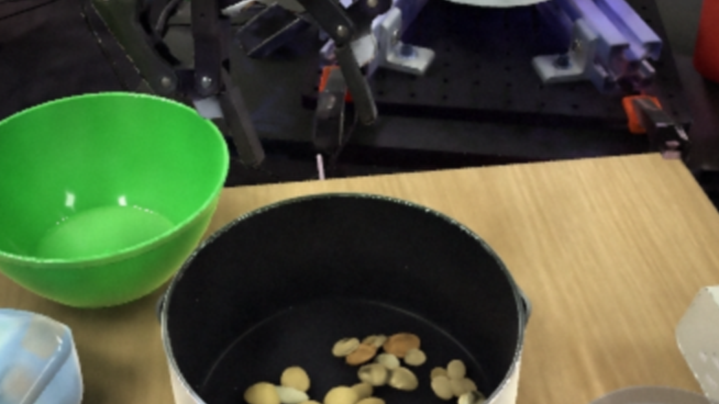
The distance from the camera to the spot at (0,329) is 433 mm.
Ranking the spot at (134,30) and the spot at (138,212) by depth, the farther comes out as the spot at (138,212).
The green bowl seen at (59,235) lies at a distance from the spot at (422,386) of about 247 mm.
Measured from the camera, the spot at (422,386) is 484 mm away.
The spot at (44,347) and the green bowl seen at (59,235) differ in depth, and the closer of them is the spot at (44,347).
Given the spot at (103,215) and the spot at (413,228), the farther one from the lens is the spot at (103,215).
